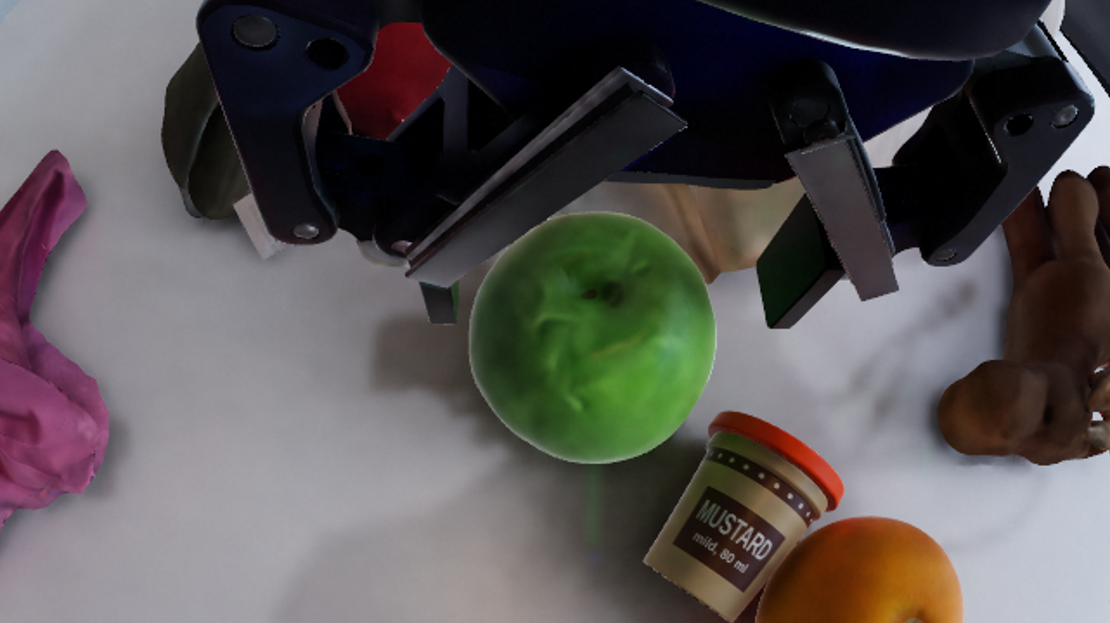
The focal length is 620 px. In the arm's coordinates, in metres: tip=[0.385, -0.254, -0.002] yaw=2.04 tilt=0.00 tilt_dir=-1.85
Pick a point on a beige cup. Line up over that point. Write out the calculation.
Beige cup: at (745, 504)
Going straight down, the gripper lands at: (584, 377)
Gap right in the picture ≈ 0.041 m
Gap up in the picture ≈ -0.053 m
Picture right, in the arm's axes = (cos(yaw), sin(yaw)) = (cos(2.04), sin(2.04)) = (-0.452, 0.892)
Picture up, in the arm's axes = (-sin(yaw), cos(yaw)) = (-0.892, -0.452)
Move = gap right × picture right + gap up × picture up = 0.041 × (-0.452, 0.892) + (-0.053) × (-0.892, -0.452) = (0.029, 0.061) m
New position = tip + move = (0.385, -0.254) + (0.029, 0.061) = (0.414, -0.193) m
Distance to move = √(0.029² + 0.061²) = 0.068 m
Lined up before the move (within 0.02 m)? 0.068 ≥ 0.02, so no
